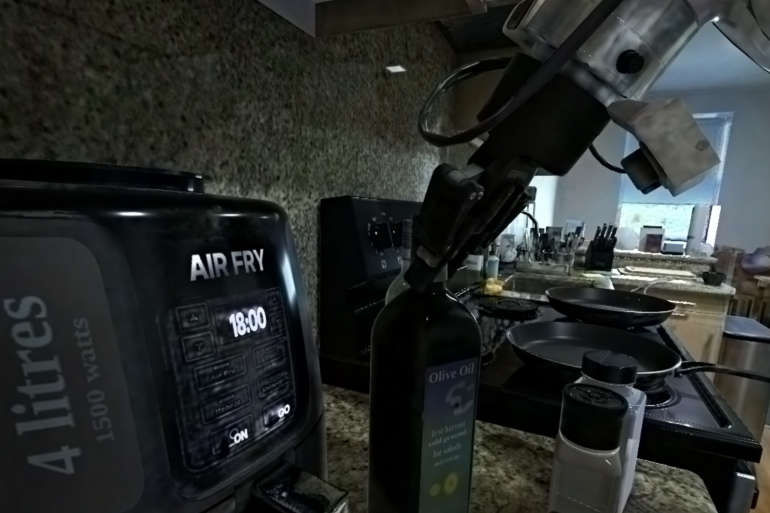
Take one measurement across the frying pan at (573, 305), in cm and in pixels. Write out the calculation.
Actual size ≈ 30.9 cm
Edges: (556, 311), (668, 300)
Size in the image = √((668 − 556)² + (311 − 300)²) = 113 px
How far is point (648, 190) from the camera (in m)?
0.272
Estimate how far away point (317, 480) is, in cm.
23.2
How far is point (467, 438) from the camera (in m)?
0.348
